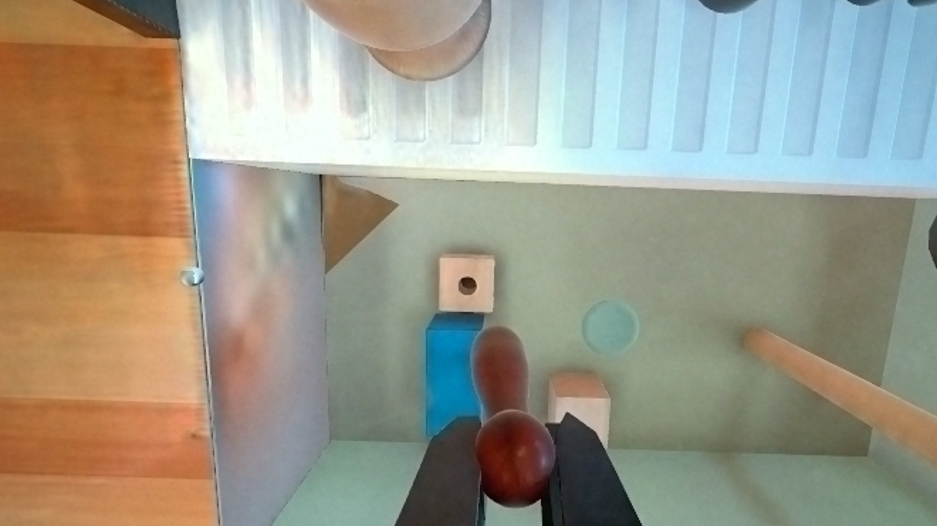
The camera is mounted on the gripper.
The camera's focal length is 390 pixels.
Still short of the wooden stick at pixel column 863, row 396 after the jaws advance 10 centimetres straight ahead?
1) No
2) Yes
1
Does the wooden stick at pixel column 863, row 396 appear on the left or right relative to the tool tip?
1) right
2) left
1
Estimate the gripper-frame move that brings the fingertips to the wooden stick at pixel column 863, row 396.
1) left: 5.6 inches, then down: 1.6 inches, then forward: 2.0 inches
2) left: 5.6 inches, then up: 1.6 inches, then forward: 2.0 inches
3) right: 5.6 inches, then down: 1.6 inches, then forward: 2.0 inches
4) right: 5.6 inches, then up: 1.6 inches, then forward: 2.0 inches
3
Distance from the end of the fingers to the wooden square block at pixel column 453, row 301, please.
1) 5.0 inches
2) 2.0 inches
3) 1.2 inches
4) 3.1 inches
1
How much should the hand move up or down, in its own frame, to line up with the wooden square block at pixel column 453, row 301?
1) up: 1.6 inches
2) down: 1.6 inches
2
